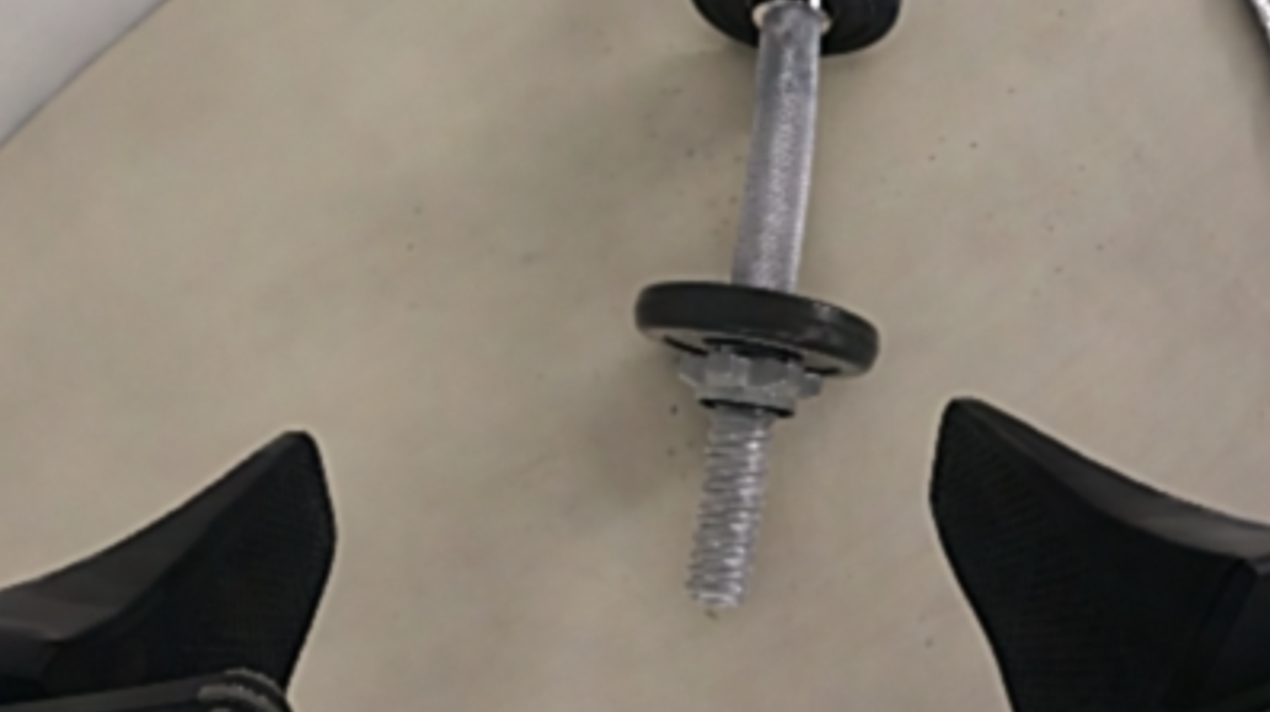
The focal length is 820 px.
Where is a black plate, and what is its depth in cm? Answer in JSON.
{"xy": [840, 336], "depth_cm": 26.0}
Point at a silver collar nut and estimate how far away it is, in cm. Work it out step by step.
Pixel: (751, 371)
Edges: (680, 374), (820, 393)
Size in pixels = sqrt((820 - 680)**2 + (393 - 374)**2) = 141 px
Real size ~ 5.2 cm
Distance = focal length * real size / size in pixels = 820 * 5.2 / 141 = 30.2 cm
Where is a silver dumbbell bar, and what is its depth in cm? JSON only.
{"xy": [770, 145], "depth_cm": 30.3}
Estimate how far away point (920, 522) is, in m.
0.32
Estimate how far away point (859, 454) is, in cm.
33.2
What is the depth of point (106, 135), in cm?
43.6
